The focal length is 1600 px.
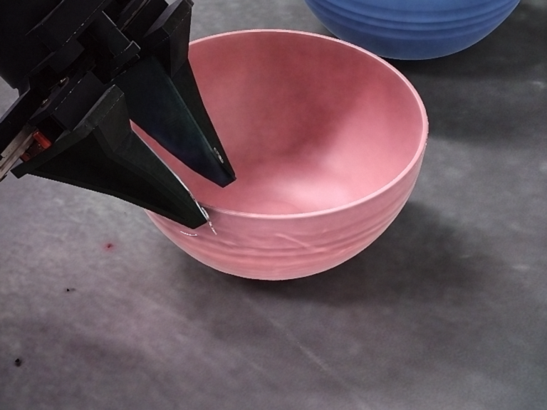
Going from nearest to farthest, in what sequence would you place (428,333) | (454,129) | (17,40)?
(17,40), (428,333), (454,129)

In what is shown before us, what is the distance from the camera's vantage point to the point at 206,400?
71.6cm

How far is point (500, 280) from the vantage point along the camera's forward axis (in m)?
0.78

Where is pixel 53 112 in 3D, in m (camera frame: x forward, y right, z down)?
(0.636, -0.087, -0.037)

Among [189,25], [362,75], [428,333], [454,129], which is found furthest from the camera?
[454,129]

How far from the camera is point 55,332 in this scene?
2.449 ft

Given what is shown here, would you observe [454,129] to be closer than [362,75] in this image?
No

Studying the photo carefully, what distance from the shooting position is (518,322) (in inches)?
29.89

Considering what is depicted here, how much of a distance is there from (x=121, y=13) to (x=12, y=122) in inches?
2.97

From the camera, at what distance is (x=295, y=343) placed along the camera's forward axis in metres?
0.74

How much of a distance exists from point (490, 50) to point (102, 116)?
1.152 feet

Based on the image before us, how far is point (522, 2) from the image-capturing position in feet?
3.18

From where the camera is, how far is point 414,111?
773mm

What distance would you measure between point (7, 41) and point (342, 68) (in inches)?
8.44

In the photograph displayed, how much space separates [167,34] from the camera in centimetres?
67.7

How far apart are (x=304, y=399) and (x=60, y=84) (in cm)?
18.2

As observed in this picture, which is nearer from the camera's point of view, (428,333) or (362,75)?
(428,333)

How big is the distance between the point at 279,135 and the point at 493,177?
11.5cm

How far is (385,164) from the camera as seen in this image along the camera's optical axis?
79.7 cm

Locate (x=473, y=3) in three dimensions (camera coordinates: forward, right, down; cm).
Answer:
(85.3, 10.7, -10.8)

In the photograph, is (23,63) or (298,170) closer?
(23,63)

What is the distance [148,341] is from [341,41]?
182mm

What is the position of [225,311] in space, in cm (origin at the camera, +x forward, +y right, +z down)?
(76.0, -2.3, 5.1)
